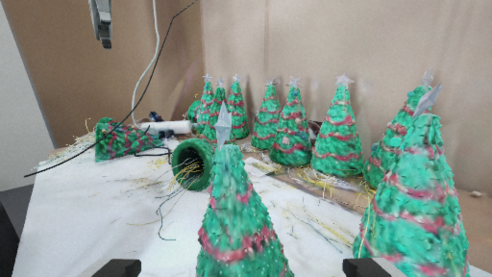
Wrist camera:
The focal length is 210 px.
how far till the fingertips are even with the white paper slip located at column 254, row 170
Report lengths in centimetres. Roughly is fine. Just the number.
38
Figure out the three-component gripper-frame offset to point column 376, row 168. Report lengths in centimetres. Roughly is fine. Just the number. Positive means right and down and forward.
[+22, -1, +28]
State whether the white paper slip appears left or right of the gripper.
right
Camera distance of point column 485, row 224, in centimetres? Roughly is fine. Just the number.
28
how much further does the gripper need to advance to be level with point column 448, row 238
Report lengths in centimetres. Roughly is fine. Just the number.
10
